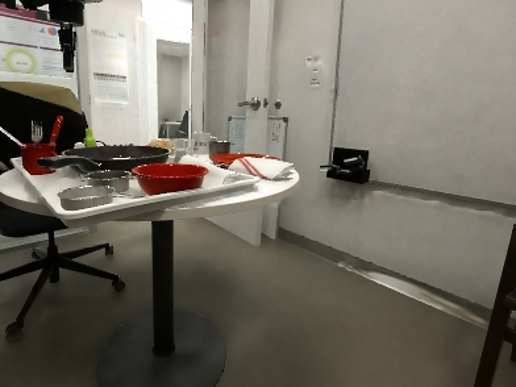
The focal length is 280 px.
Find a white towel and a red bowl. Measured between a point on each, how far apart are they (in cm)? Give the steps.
White towel: at (258, 169), depth ~ 80.4 cm
Red bowl: at (155, 182), depth ~ 54.0 cm
Offset in the image plane ~ 23.5 cm
Depth offset = 80.4 - 54.0 = 26.4 cm
Distance = sqrt(offset in the image plane**2 + depth offset**2) = sqrt(23.5**2 + 26.4**2) = 35.3 cm
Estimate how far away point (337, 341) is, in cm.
116.7
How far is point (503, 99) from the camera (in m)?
1.145
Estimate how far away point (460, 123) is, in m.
1.255
